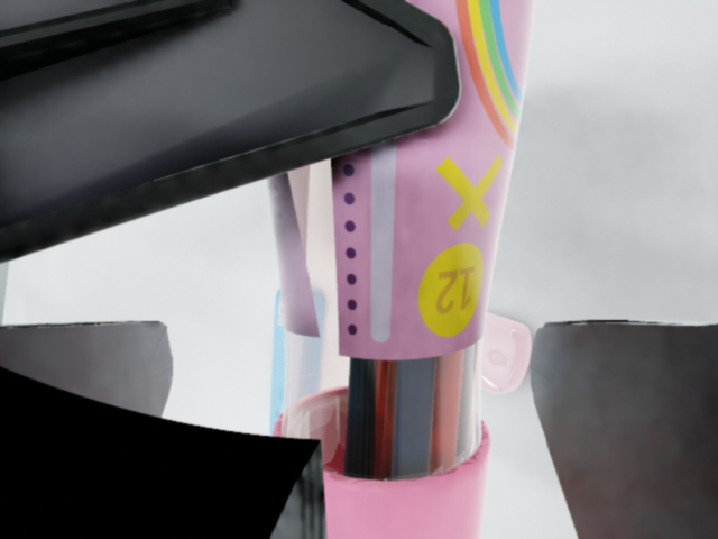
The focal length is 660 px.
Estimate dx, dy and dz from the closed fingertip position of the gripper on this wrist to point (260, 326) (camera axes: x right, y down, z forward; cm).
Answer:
(-5.5, 2.5, 25.7)

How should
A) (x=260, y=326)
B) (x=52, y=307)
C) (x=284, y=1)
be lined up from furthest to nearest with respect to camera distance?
(x=52, y=307) → (x=260, y=326) → (x=284, y=1)

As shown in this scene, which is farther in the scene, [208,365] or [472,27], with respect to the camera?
[208,365]

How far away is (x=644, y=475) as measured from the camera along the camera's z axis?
79 millimetres

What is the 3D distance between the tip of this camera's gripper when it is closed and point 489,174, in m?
0.035

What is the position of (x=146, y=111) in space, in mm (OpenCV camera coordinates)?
(-29, -22, 90)

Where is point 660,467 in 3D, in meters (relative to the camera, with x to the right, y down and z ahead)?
(0.034, 0.023, 0.075)

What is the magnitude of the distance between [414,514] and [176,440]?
0.106m

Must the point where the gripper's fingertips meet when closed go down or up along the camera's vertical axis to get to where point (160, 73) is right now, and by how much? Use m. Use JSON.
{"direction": "up", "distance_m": 0.034}

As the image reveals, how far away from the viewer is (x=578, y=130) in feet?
0.810

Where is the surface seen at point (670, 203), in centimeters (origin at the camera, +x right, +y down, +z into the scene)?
(10.6, -2.2, 22.3)

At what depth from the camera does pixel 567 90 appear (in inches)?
9.87

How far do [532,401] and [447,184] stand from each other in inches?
6.93

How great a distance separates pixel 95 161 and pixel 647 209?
194 mm

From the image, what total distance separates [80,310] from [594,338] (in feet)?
1.725

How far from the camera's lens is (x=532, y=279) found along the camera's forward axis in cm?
25.8

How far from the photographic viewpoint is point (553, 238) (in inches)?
9.94

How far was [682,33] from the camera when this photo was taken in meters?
0.222

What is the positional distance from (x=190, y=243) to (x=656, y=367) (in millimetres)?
387

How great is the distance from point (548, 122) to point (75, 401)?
10.22 inches

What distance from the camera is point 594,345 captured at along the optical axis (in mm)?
94

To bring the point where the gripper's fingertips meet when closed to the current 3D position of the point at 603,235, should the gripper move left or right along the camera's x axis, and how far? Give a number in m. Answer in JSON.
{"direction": "right", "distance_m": 0.091}

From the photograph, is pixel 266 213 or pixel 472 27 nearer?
pixel 472 27

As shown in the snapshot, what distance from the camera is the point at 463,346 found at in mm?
115

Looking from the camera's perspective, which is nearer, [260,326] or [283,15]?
[283,15]

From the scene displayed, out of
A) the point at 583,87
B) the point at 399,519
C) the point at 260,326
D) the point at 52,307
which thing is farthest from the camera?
the point at 52,307

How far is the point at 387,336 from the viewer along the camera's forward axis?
0.109 metres
